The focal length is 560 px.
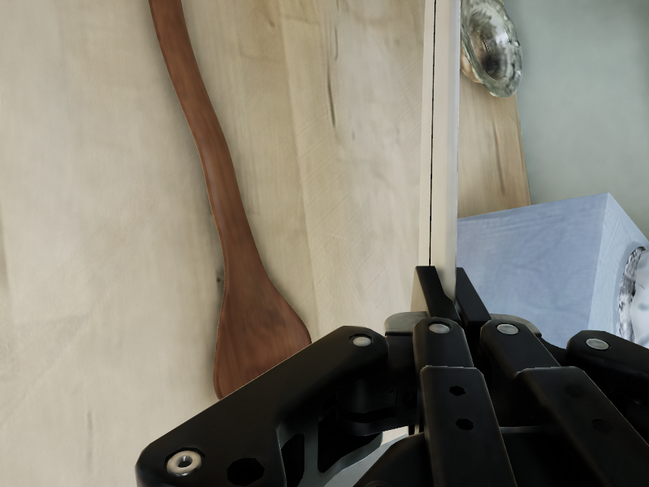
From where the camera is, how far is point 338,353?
11.7cm

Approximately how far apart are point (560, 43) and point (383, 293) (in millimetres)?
300

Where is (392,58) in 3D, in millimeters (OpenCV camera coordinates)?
(52, -142, 429)

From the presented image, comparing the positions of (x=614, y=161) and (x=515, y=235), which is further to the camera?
(x=614, y=161)

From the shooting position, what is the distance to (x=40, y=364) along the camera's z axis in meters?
0.257

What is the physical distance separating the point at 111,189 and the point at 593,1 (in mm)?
433

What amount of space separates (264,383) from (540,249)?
29.5 cm

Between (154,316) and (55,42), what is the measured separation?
0.464 ft

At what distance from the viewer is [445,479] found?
0.257 feet

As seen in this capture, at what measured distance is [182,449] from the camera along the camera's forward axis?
0.090 meters

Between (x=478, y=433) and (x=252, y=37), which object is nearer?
(x=478, y=433)

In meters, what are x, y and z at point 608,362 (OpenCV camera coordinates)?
(0.060, 0.025, 0.116)

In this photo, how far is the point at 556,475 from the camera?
3.49 inches

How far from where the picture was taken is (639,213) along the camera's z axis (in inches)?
18.33

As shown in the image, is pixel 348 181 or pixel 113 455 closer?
pixel 113 455

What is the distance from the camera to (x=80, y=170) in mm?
277

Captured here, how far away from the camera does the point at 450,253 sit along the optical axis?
5.82 inches
